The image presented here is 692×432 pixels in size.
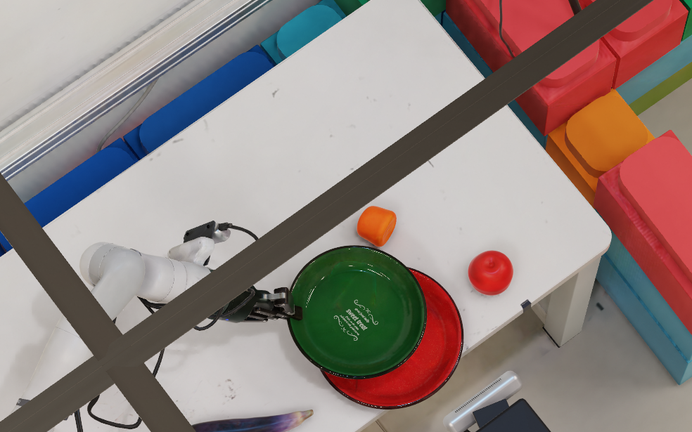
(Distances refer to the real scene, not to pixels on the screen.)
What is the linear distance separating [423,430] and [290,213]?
0.632m

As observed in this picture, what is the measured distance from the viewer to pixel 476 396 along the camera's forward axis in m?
3.655

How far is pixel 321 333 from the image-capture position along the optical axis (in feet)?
14.017

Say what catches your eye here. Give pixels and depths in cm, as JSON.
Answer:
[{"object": "red tomato", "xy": [496, 265], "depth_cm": 433.5}, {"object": "green plate", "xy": [356, 328], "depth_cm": 428.0}]

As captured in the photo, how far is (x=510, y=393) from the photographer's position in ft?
12.008

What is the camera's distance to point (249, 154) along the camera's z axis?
447.1cm

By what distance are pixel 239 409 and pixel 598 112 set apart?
884 mm

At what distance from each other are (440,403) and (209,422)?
2.371 feet

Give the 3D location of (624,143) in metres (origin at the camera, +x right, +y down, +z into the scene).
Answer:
(0.494, -0.128, 4.684)

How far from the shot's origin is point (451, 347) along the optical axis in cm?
433.5

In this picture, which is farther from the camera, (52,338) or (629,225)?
(629,225)

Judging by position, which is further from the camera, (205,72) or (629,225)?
(205,72)

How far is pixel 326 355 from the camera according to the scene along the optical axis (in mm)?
4259

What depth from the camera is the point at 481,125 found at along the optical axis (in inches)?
176.53

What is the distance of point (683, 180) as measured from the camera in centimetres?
449.7

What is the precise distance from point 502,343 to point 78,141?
86.9 cm

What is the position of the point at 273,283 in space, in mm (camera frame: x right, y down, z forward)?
(-121, 112, 4395)

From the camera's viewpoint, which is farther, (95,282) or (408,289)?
(408,289)
